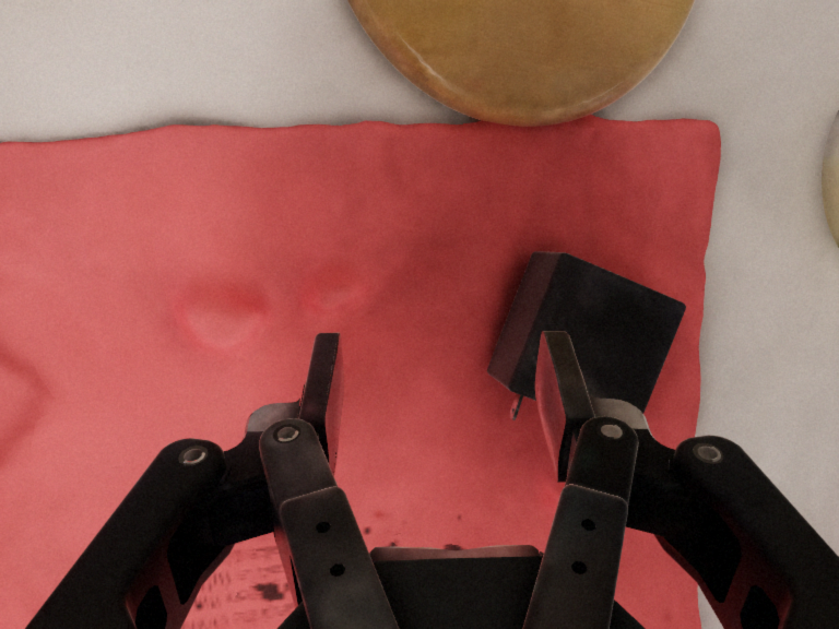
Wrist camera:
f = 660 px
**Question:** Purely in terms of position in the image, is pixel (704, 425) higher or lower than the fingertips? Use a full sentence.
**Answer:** Pixel (704, 425) is lower in the image.

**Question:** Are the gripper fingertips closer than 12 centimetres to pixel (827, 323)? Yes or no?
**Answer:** no

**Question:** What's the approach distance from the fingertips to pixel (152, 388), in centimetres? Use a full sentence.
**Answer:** Depth-wise, along the approach, pixel (152, 388) lies in front of the fingers by 4.6 centimetres.

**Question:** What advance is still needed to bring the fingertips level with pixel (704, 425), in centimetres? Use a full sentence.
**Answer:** Counting only the direction the gripper points, pixel (704, 425) is ahead of the jaw tips by 9.5 centimetres.

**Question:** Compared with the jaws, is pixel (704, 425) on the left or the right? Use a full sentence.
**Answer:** With respect to the fingers, pixel (704, 425) is located on the right.

